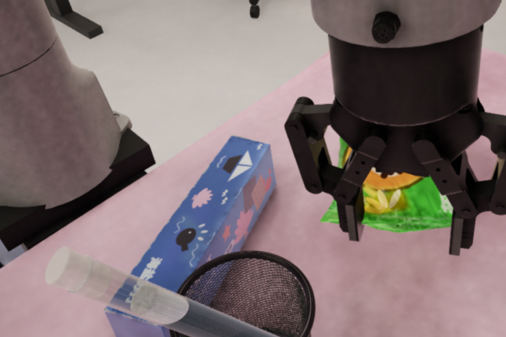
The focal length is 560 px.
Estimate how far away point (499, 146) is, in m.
0.30
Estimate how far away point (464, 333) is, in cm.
41.4
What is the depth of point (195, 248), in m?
0.44
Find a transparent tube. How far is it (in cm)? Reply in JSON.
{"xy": [98, 282], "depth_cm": 28.6}
